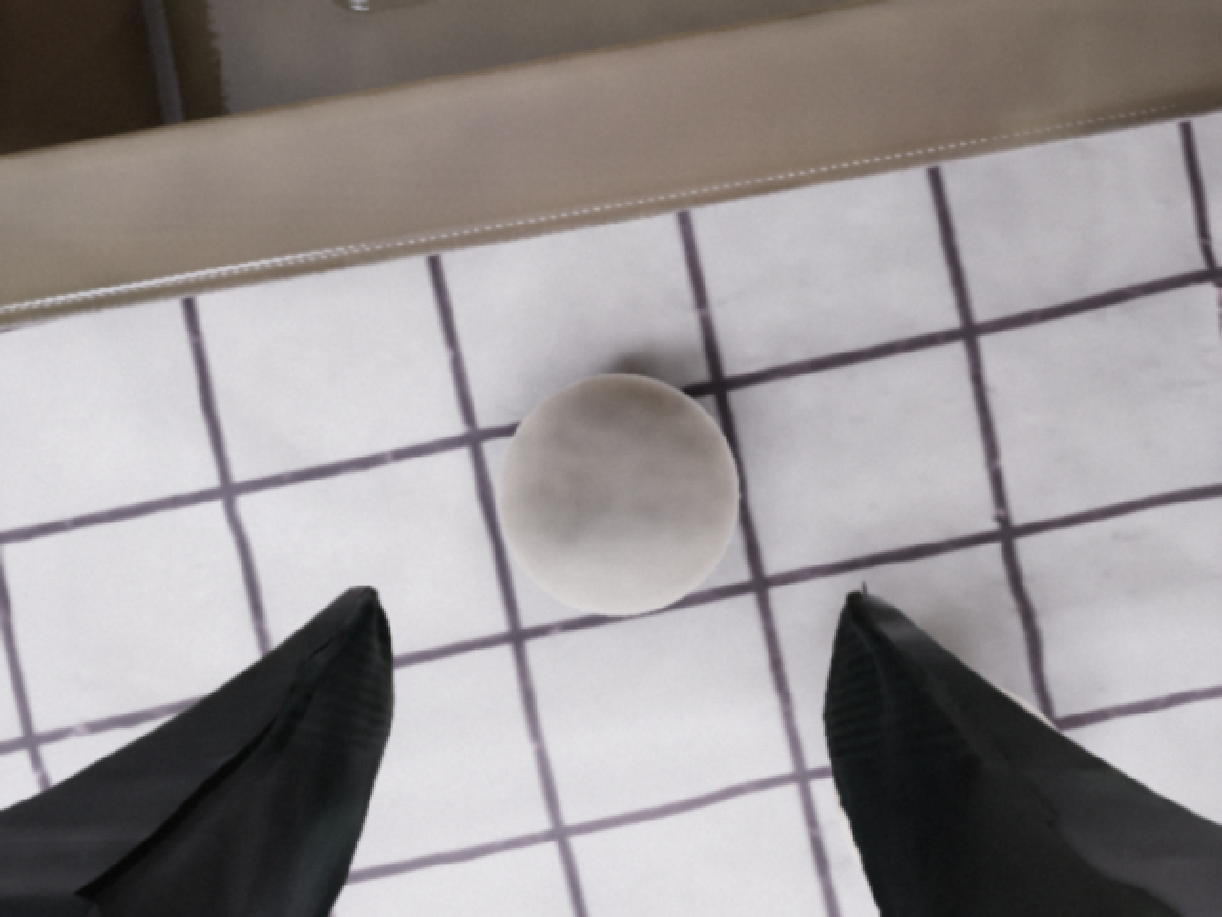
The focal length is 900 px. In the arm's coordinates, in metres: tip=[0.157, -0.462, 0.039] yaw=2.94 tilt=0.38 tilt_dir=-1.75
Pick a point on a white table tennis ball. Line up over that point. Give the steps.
White table tennis ball: pixel (642, 528)
Spot straight below the gripper: (619, 612)
Error right in the picture: about 0.003 m
Error up in the picture: about 0.015 m
Picture right, in the arm's axes = (cos(yaw), sin(yaw)) = (cos(2.94), sin(2.94)) = (-0.980, 0.200)
Picture up, in the arm's axes = (-sin(yaw), cos(yaw)) = (-0.200, -0.980)
Move = error right * picture right + error up * picture up = 0.003 * (-0.980, 0.200) + 0.015 * (-0.200, -0.980) = (-0.006, -0.014) m
New position = tip + move = (0.157, -0.462) + (-0.006, -0.014) = (0.151, -0.476) m
Length of the move = sqrt((-0.006)^2 + (-0.014)^2) = 0.015 m
Lined up before the move (within 0.02 m)? 0.015 < 0.02, so yes
